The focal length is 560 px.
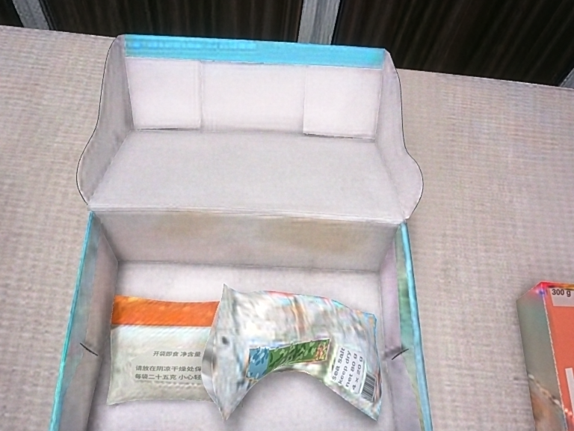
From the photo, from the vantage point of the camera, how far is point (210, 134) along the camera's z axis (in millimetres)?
634

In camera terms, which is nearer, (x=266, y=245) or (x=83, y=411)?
(x=83, y=411)

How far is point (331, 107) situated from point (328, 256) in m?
0.180

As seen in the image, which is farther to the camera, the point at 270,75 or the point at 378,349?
the point at 270,75

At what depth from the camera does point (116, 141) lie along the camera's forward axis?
1.906 ft

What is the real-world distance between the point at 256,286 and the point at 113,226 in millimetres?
150

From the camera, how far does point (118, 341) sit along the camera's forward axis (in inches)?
20.14

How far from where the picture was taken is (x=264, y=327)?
477 mm

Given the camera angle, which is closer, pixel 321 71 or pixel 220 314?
pixel 220 314

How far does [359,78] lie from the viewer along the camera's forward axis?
61.9 centimetres

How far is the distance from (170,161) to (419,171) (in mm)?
244

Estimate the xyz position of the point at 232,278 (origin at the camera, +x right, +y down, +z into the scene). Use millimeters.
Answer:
(-55, 63, 562)

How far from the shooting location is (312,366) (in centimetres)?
49.6

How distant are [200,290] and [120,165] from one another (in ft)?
0.477

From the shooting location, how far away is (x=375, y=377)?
505 millimetres

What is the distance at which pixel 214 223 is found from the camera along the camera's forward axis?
50.1cm

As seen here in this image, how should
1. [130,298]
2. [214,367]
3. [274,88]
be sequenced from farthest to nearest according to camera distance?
[274,88] → [130,298] → [214,367]

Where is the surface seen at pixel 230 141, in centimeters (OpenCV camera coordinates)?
(-6.2, -8.1, 61.9)

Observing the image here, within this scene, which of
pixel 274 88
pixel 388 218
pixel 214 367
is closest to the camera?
pixel 214 367

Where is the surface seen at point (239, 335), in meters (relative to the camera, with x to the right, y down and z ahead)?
(-0.040, 0.100, 0.471)

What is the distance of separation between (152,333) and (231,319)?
8.3cm

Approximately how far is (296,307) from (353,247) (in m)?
0.081

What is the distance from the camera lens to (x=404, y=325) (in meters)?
0.474
